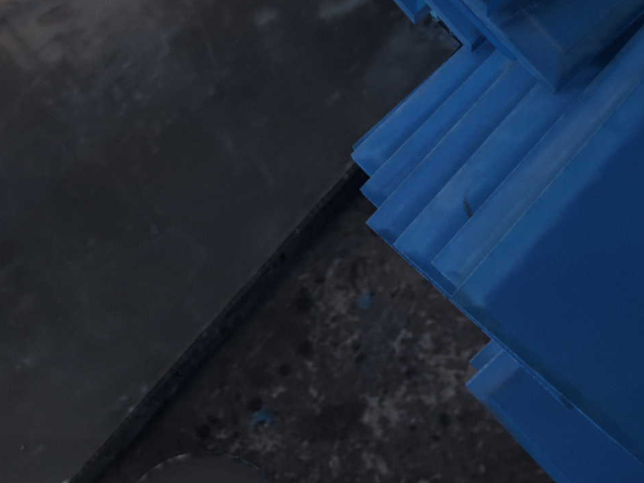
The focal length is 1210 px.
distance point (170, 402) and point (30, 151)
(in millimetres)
about 168 mm
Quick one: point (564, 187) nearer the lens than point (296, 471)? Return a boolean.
true
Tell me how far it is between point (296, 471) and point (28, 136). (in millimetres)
about 250 mm
